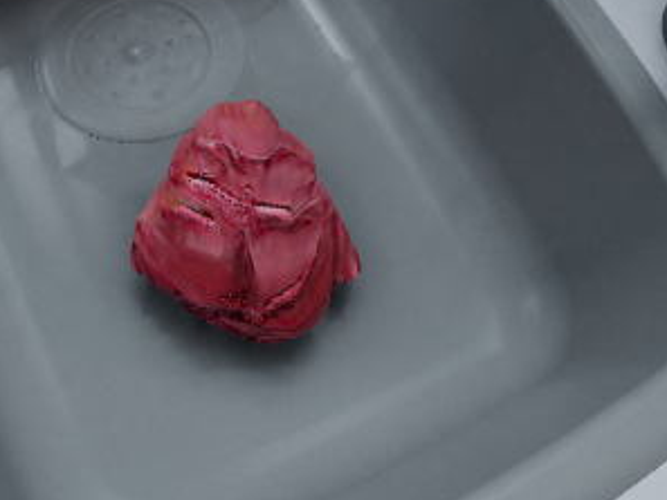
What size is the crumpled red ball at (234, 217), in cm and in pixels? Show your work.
True size ≈ 4.5 cm
Endpoints: (170, 163), (329, 298)
Size in pixels = √((329 − 170)² + (298 − 163)²) = 209 px
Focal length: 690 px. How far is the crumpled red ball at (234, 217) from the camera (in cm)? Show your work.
Depth = focal length × true size / size in pixels = 690 × 4.5 / 209 = 14.9 cm
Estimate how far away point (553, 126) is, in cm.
15.1
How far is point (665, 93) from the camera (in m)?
0.14
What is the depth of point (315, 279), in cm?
14.7
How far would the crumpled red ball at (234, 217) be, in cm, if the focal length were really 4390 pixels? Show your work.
Depth = focal length × true size / size in pixels = 4390 × 4.5 / 209 = 94.5 cm
